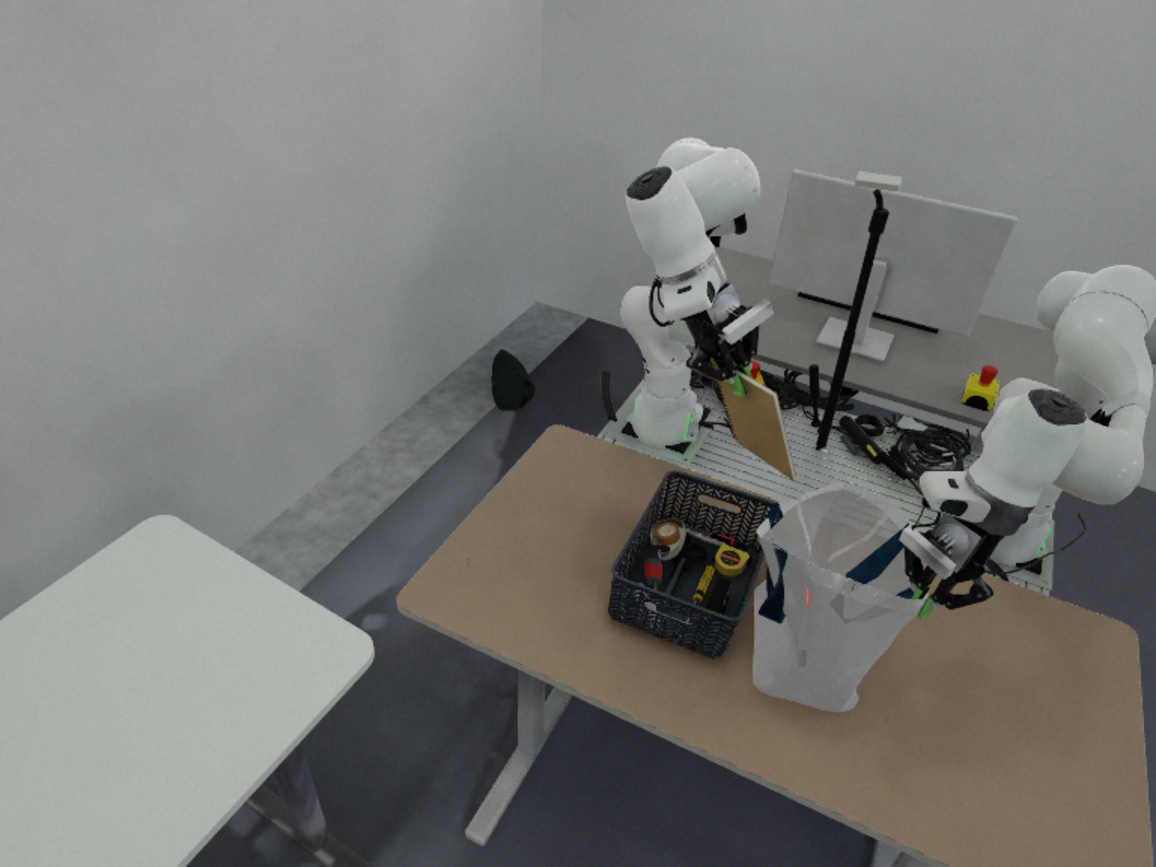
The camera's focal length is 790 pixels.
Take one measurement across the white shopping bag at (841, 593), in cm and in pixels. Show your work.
Physical size ≈ 36.8 cm
Edges: (838, 711), (844, 481)
Size in the image = √((844 - 838)² + (711 - 481)²) = 230 px
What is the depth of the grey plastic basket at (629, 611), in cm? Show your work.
Physical size ≈ 31.5 cm
Edges: (662, 639), (713, 481)
Size in the image = √((713 - 662)² + (639 - 481)²) = 166 px
Distance = focal length × physical size / size in the image = 790 × 31.5 / 166 = 149.9 cm
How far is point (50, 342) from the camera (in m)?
1.84
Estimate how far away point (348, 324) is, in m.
2.79
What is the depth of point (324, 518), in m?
2.79
